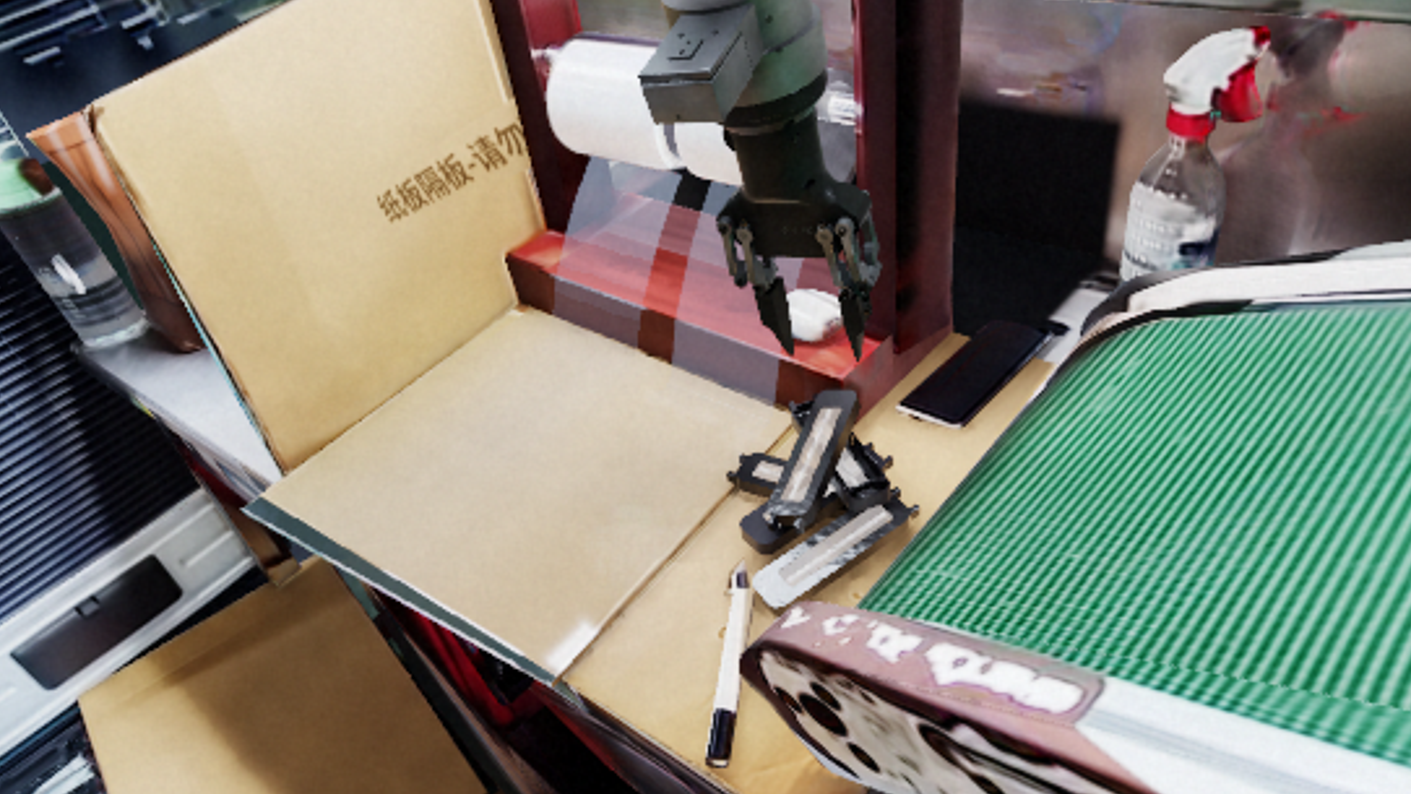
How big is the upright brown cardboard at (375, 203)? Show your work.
True size ~ 32.3 cm
Edges: (270, 8), (456, 351)
Apparent size = sqrt((456 - 270)**2 + (351 - 8)**2) = 390 px
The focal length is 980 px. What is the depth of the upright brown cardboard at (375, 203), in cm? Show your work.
Depth = focal length * true size / apparent size = 980 * 32.3 / 390 = 81.2 cm
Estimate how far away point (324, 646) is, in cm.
121.4
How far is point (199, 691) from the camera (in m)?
1.191
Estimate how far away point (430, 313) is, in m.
0.898
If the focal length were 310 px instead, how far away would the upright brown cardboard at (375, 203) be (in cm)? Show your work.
Depth = focal length * true size / apparent size = 310 * 32.3 / 390 = 25.7 cm
